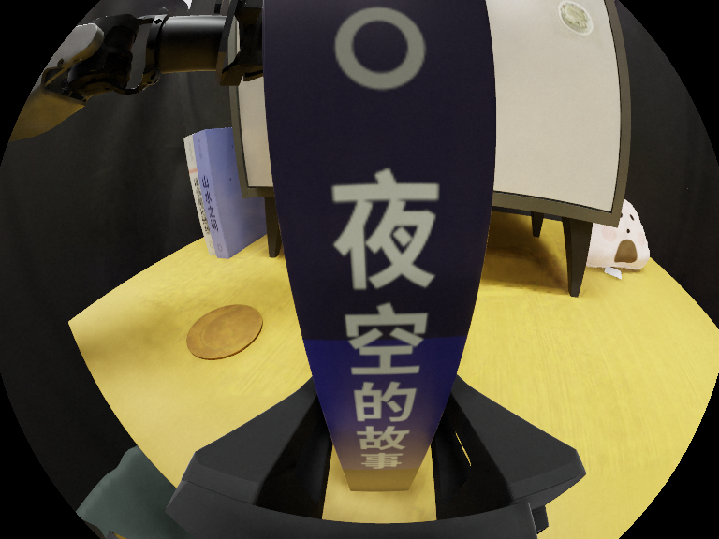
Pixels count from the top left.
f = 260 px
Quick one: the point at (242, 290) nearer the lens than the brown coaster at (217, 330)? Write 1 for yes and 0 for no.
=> 0
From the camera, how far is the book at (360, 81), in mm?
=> 32 mm.
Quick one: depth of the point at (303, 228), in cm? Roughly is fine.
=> 4 cm from the camera.
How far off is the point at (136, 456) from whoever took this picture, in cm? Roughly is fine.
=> About 59 cm.
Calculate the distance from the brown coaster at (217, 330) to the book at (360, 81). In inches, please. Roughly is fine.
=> Looks like 12 in.
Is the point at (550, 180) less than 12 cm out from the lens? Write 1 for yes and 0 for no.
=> 0
